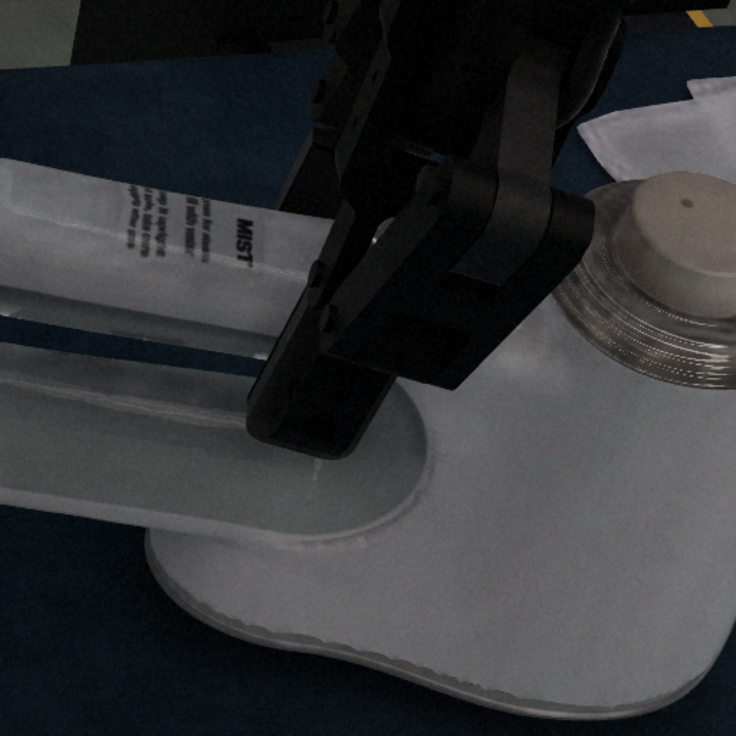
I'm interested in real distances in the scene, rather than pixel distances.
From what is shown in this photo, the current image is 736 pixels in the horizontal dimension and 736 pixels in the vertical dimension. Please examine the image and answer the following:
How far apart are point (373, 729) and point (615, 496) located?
0.083 m

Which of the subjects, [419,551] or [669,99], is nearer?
[419,551]

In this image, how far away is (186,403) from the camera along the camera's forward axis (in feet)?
1.629

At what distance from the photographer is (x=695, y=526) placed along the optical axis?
1.591ft

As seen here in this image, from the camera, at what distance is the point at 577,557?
1.598 ft

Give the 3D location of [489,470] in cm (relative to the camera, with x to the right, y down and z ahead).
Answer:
(2.4, 2.0, 48.4)

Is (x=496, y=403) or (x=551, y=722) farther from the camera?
(x=551, y=722)

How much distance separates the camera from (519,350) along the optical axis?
470mm

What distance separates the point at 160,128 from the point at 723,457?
231 millimetres

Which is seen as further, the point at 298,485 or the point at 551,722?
the point at 551,722

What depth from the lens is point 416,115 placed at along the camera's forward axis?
0.417m

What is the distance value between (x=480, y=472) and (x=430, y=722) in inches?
2.77

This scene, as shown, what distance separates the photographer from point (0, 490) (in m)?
0.488

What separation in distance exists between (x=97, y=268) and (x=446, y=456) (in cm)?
8.0

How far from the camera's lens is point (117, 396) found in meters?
0.492

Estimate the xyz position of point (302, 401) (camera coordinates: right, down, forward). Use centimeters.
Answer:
(-1.2, 0.6, 45.4)

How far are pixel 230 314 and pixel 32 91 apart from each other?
210 millimetres

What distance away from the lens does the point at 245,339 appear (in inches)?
18.43

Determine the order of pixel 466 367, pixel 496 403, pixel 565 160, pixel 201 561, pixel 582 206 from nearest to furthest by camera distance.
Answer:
1. pixel 582 206
2. pixel 466 367
3. pixel 496 403
4. pixel 201 561
5. pixel 565 160

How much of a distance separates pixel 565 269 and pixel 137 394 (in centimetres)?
13.3

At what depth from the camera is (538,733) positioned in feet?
1.744

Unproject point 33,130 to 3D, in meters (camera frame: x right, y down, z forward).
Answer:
(-0.087, -0.062, 0.641)

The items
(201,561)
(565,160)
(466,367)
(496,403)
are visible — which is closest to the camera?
(466,367)
